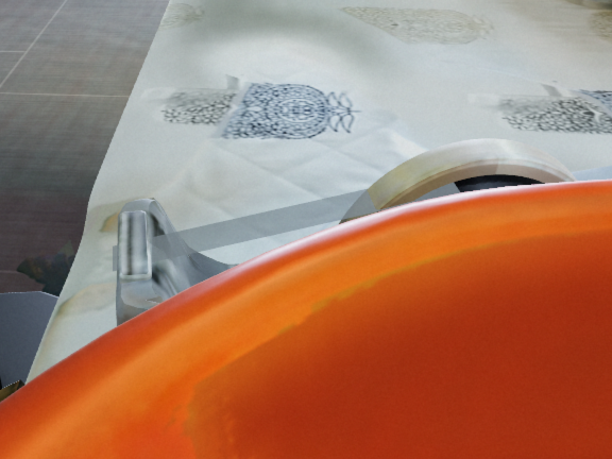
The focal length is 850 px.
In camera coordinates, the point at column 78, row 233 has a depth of 66.9 inches.
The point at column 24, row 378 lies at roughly 36.5 inches from the camera.
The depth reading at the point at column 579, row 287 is 8.4 inches.
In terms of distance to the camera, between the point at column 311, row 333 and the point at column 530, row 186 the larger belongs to the point at column 530, row 186.
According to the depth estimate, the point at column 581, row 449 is 9.3 inches from the camera.
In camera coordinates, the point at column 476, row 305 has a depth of 8.1 inches.
